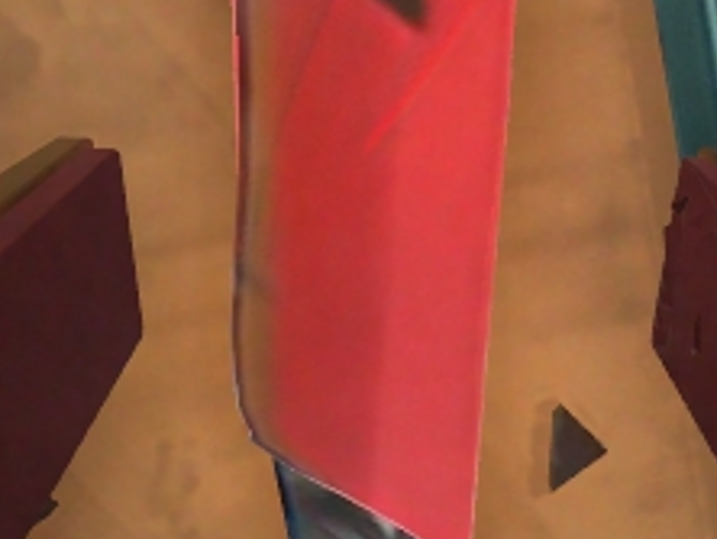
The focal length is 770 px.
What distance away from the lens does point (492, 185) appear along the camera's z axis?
0.09 meters

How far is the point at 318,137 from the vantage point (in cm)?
8.8

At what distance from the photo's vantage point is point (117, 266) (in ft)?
0.25

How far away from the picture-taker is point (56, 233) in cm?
6.2

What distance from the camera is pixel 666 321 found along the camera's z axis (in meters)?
0.08

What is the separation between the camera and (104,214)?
0.238 feet

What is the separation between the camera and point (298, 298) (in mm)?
93

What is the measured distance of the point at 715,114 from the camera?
0.10 meters

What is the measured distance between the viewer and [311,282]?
0.303 ft

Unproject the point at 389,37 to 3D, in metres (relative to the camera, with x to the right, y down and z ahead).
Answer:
(0.004, -0.026, 0.085)
